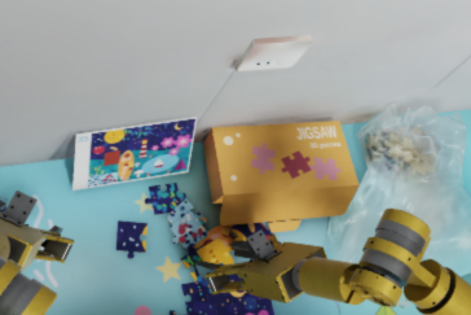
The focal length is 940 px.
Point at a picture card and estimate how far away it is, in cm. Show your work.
Pixel: (144, 158)
Edges: (74, 162), (192, 145)
Size in pixels = sqrt((192 - 74)^2 + (162 - 145)^2) = 119 px
Physical size: about 17.8 cm
Distance = focal length * physical size / size in pixels = 940 * 17.8 / 119 = 140.6 cm
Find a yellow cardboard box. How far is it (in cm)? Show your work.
Pixel: (247, 158)
Edges: (209, 181), (355, 173)
Size in pixels = sqrt((355 - 209)^2 + (181 - 173)^2) = 146 px
Physical size: about 23.6 cm
Distance = focal length * physical size / size in pixels = 940 * 23.6 / 146 = 151.9 cm
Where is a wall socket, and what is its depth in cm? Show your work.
Pixel: (281, 49)
Edges: (241, 56), (306, 50)
Size in pixels = sqrt((306 - 241)^2 + (56 - 50)^2) = 65 px
Physical size: about 8.5 cm
Distance = focal length * physical size / size in pixels = 940 * 8.5 / 65 = 122.9 cm
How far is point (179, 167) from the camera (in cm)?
146.0
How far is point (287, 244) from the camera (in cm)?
131.4
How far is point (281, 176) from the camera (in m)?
1.472
